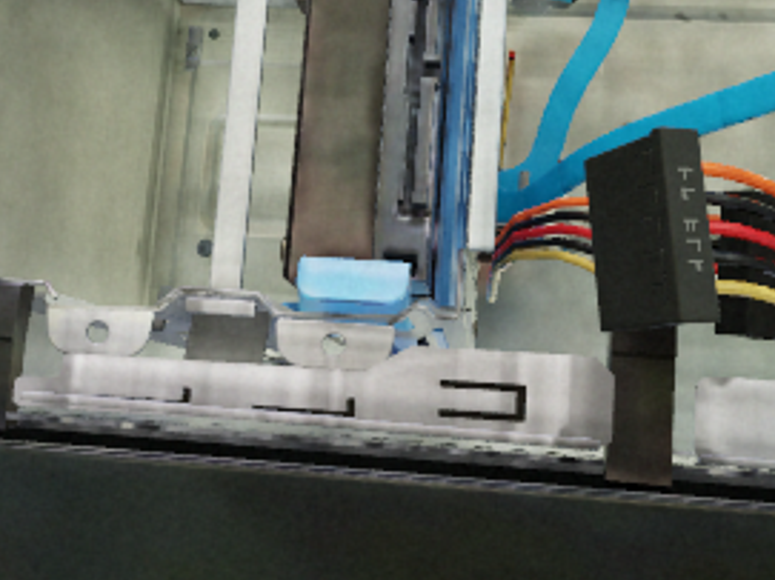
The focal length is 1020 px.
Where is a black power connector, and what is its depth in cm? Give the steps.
Position in the image: (630, 184)
Opposite edges: (644, 328), (656, 128)
Size in the image = sqrt((656 - 644)^2 + (328 - 128)^2) = 200 px
True size ≈ 2.5 cm
Distance = focal length * true size / size in the image = 1020 * 2.5 / 200 = 12.8 cm
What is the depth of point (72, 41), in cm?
24.8
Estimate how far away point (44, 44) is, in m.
0.23
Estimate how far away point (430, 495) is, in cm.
13.2
